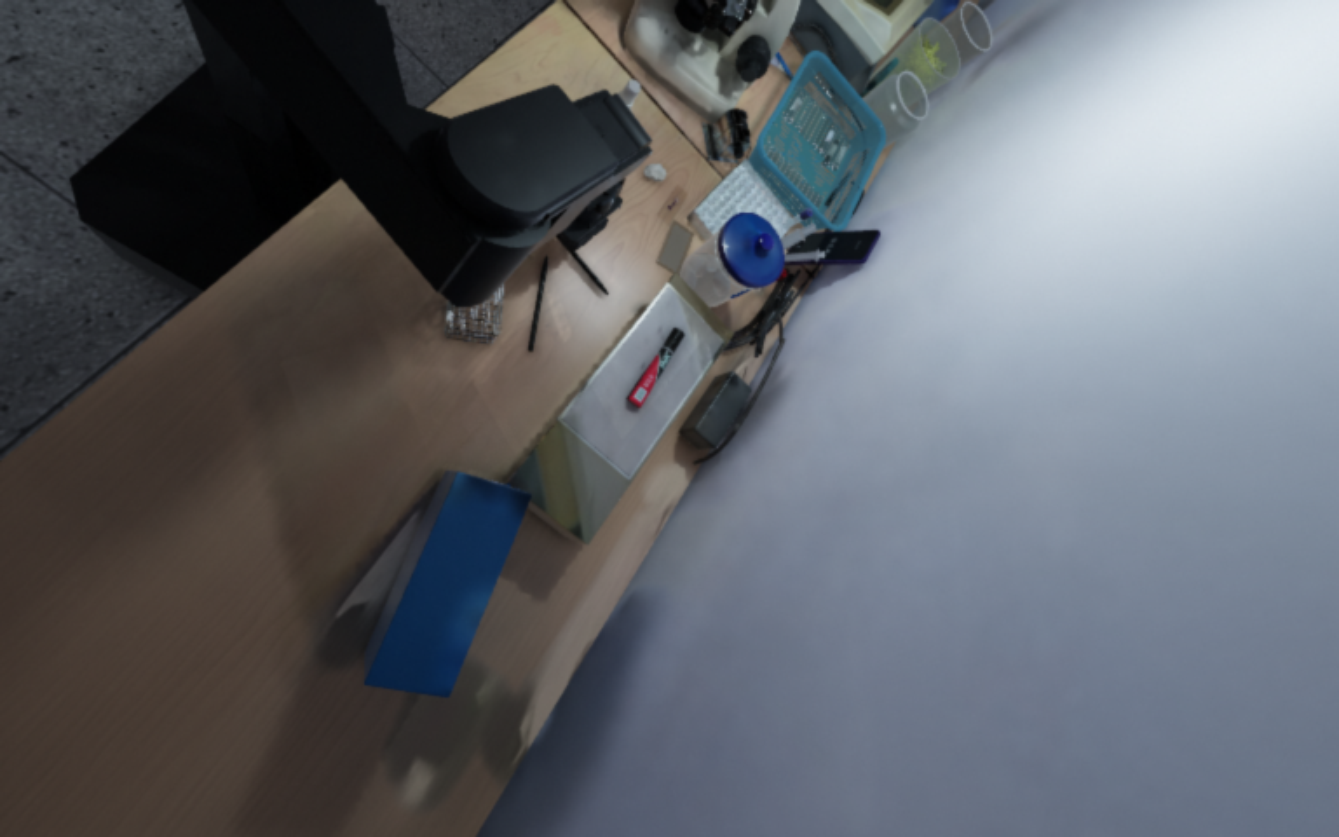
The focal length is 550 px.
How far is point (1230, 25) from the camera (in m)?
0.603
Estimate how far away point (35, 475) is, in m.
0.530
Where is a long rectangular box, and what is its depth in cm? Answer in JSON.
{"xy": [570, 494], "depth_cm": 70.1}
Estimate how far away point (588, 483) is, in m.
0.713
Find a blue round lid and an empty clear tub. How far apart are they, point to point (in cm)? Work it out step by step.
Blue round lid: at (743, 244), depth: about 78.5 cm
Empty clear tub: at (970, 32), depth: about 119.7 cm
Difference in the image plane: about 81.4 cm
Depth difference = 119.7 - 78.5 = 41.2 cm
Distance = sqrt(difference in the image plane^2 + depth difference^2) = sqrt(81.4^2 + 41.2^2) = 91.2 cm
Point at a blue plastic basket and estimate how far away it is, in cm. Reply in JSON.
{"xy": [856, 105], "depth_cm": 108.2}
